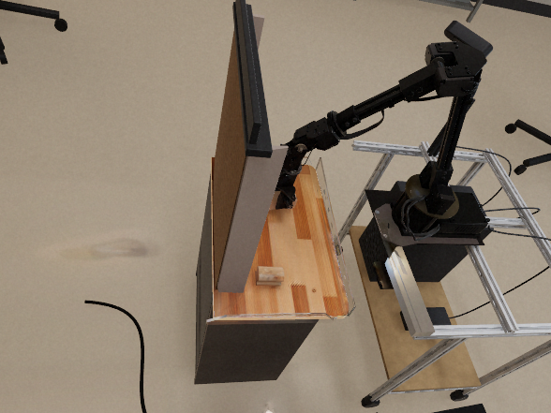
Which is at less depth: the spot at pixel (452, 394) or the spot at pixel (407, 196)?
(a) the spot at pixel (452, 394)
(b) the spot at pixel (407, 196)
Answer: b
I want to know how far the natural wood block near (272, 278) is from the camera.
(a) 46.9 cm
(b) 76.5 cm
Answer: b
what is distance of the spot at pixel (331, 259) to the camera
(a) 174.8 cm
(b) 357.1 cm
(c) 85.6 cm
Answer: c
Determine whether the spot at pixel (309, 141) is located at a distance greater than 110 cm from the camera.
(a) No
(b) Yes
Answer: a
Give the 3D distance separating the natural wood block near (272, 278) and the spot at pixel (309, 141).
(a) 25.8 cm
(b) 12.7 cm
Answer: a
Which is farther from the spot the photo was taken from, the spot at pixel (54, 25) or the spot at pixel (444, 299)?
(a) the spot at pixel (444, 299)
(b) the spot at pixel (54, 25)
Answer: b
